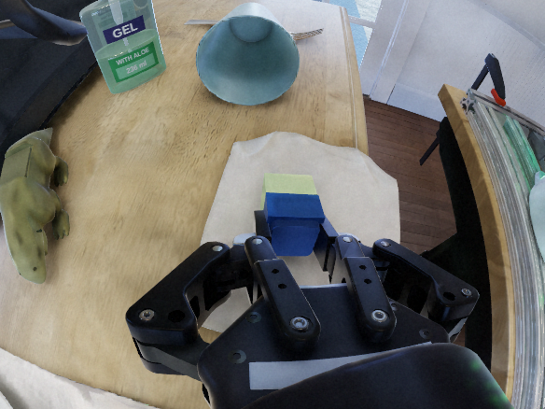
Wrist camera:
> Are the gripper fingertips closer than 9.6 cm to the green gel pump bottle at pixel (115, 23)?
No
